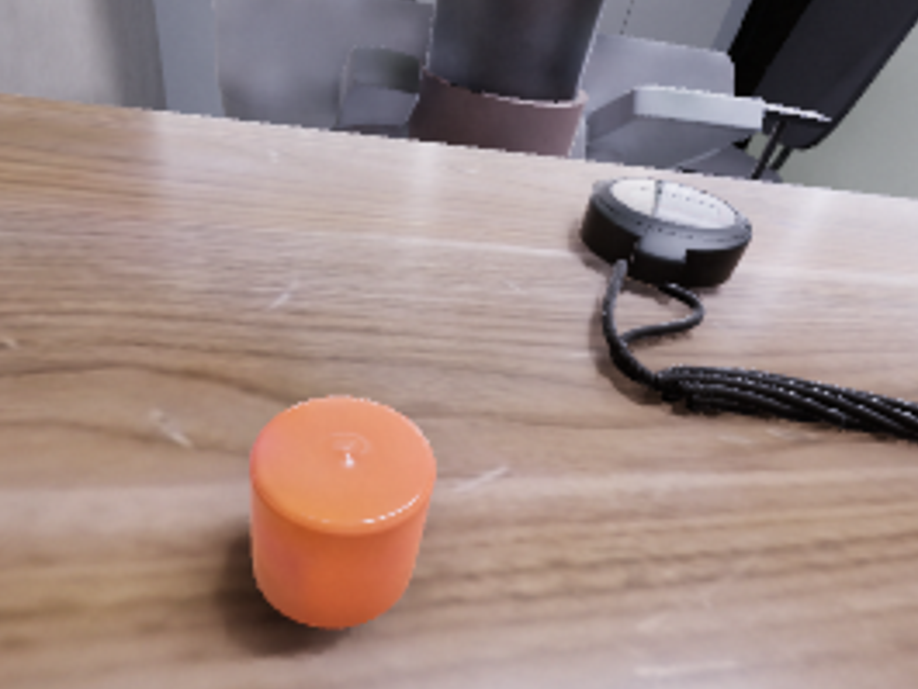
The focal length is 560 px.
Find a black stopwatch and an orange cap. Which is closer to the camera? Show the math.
Black stopwatch: pixel (618, 219), depth ~ 19.1 cm
Orange cap: pixel (348, 545), depth ~ 7.2 cm
Compare the depths: 7.2 < 19.1
Closer to the camera: orange cap
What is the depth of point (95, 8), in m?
1.578
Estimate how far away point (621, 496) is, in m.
0.117
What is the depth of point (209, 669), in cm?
7.9
